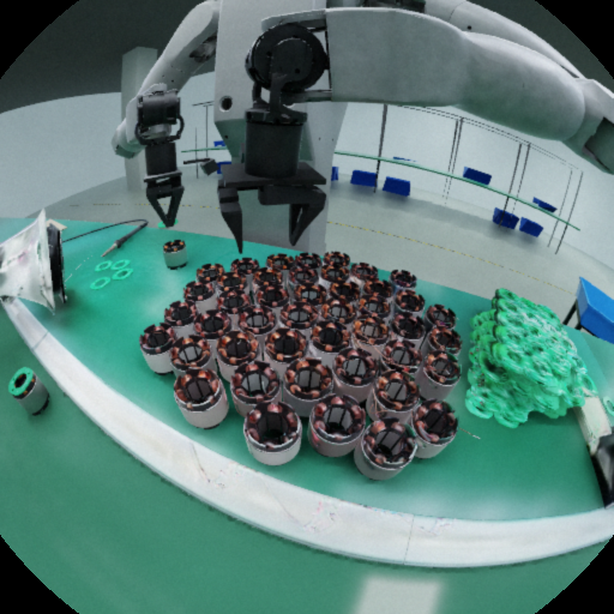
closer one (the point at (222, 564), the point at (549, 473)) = the point at (222, 564)
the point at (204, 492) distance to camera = 159 millimetres
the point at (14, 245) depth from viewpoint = 203 millimetres
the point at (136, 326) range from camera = 302 millimetres
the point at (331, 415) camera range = 208 millimetres
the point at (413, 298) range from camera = 334 millimetres
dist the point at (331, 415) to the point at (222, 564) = 157 millimetres
